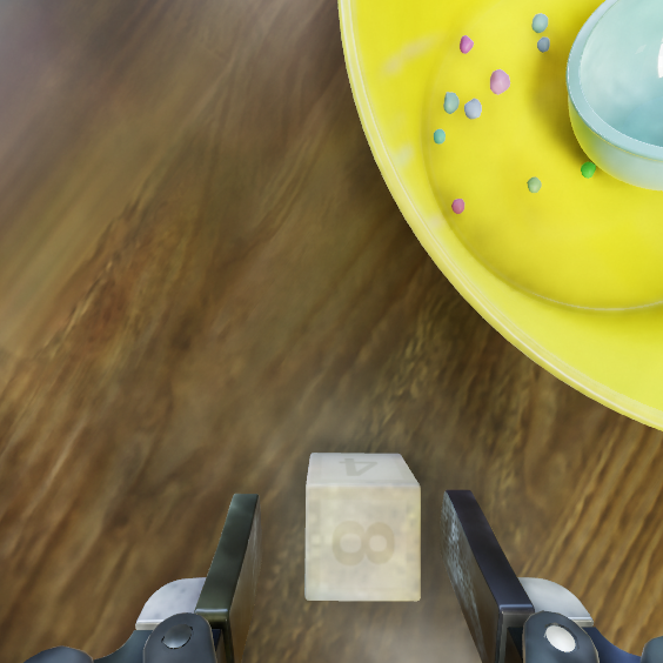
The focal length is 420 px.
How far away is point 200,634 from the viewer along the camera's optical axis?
78 millimetres

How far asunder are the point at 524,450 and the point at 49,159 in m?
0.187

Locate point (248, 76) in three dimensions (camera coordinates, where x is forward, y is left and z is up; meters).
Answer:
(0.142, 0.028, 0.087)

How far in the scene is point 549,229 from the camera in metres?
0.136

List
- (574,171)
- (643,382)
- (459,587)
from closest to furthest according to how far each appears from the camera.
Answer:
1. (643,382)
2. (459,587)
3. (574,171)

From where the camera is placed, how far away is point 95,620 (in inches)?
5.50

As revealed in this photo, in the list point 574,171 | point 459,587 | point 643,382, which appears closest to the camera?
point 643,382

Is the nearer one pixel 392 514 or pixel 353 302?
pixel 392 514

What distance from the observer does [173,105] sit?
14.1cm

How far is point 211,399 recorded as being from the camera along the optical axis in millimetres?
141

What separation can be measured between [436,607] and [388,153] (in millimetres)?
141

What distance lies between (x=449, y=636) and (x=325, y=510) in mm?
73

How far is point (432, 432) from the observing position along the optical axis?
14.1 cm

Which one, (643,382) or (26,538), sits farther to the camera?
(26,538)

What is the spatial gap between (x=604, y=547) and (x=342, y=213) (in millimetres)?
141

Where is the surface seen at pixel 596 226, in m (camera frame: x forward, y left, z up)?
(0.136, -0.086, 0.034)

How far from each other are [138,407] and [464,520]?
10.5cm

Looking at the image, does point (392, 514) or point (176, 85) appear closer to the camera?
point (392, 514)

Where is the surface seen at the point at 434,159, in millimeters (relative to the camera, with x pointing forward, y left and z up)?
(135, -33, 56)

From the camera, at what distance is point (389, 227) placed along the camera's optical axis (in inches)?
5.58

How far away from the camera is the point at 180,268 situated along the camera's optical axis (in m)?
0.141

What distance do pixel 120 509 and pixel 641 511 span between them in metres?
0.172

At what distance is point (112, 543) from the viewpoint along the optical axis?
14.0 cm
